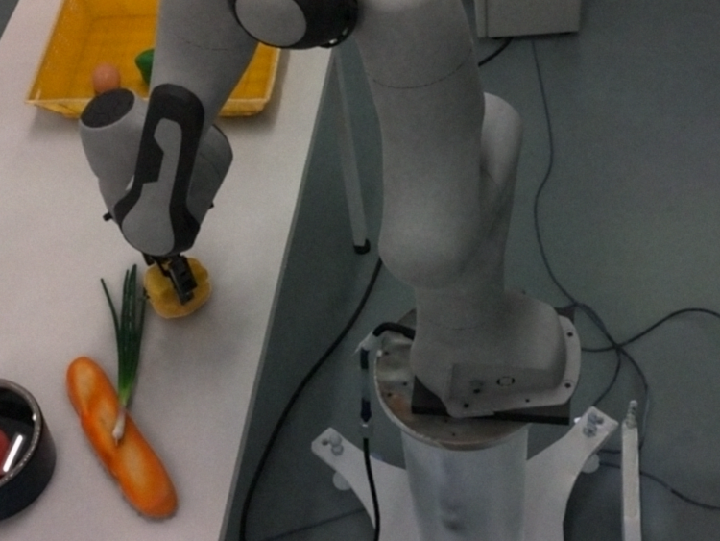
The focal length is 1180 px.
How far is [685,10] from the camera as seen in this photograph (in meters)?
3.068

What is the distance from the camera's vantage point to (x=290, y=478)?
2.334 m

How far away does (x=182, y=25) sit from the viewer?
116.5cm

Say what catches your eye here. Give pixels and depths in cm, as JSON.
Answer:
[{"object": "glass pot lid", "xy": [2, 425], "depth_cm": 145.9}, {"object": "green onion", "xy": [122, 352], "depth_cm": 161.1}, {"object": "orange baguette", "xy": [92, 392], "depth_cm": 155.7}, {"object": "black pot", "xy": [41, 464], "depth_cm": 147.6}]

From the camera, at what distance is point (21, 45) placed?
2070 mm

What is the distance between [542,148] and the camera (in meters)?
2.816

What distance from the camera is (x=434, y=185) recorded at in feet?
3.941

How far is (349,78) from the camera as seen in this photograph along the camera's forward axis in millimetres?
3037

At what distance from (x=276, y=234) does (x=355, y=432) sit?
2.486ft

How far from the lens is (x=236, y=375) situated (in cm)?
159.1

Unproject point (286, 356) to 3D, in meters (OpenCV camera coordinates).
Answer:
(-0.157, 0.185, 2.516)

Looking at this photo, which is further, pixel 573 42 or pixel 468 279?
pixel 573 42

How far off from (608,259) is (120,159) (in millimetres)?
1457

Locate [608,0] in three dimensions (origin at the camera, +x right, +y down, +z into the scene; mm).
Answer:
(658, -715, 3122)

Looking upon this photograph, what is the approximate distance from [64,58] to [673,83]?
1.577 metres

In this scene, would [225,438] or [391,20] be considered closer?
[391,20]

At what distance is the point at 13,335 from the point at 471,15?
1.837 meters

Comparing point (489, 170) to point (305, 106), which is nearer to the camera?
point (489, 170)
